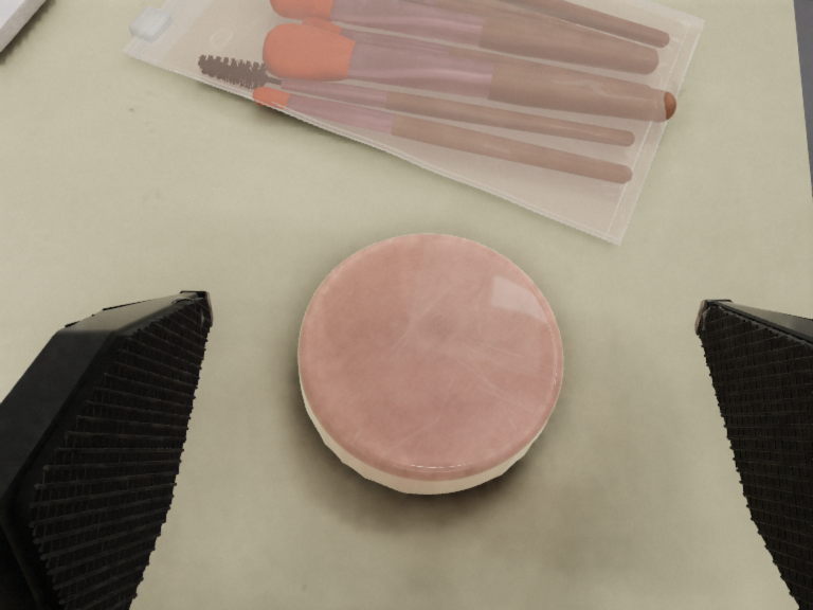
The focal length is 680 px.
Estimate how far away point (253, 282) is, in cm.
16.2
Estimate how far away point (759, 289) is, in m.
0.166
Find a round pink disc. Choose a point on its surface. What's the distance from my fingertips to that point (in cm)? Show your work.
Where the fingertips would meet: at (454, 315), depth ≈ 10.6 cm
Round pink disc: at (461, 358), depth ≈ 13.7 cm
Forward = object depth − fingertip depth = 13.7 − 10.6 = 3.1 cm
Right of the fingertips ≈ 0.4 cm
Down from the fingertips ≈ 0.9 cm
Straight-line distance = √(forward² + right² + down²) = √(3.1² + 0.4² + 0.9²) = 3.3 cm
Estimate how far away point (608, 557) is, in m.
0.137
